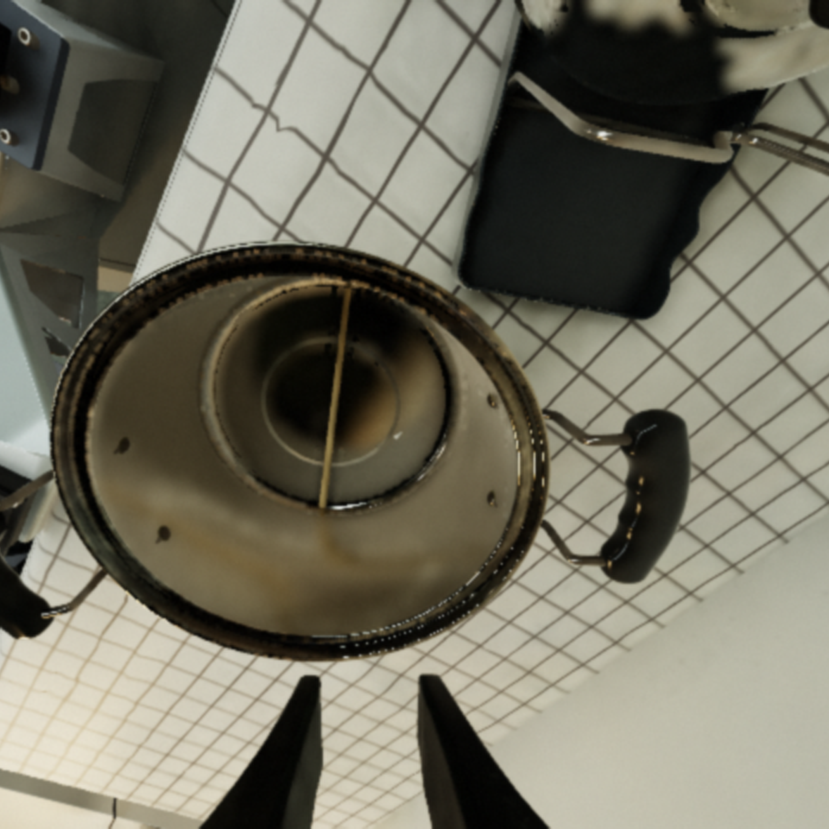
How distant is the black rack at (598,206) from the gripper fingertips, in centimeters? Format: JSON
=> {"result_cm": 29.0}
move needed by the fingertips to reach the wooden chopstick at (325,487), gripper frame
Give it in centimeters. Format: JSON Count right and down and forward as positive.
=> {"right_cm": -3.7, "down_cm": -1.4, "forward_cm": 20.1}
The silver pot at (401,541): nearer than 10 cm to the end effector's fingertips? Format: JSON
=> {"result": false}
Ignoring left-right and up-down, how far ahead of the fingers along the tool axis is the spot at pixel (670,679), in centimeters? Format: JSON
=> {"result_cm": 25.0}
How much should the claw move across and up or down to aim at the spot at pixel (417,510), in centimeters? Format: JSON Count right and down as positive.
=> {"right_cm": 3.8, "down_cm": -0.1}
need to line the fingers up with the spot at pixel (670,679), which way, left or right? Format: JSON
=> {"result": "right"}
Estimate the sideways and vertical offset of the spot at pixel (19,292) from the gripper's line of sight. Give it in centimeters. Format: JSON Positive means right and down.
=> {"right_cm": -30.5, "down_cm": -18.3}
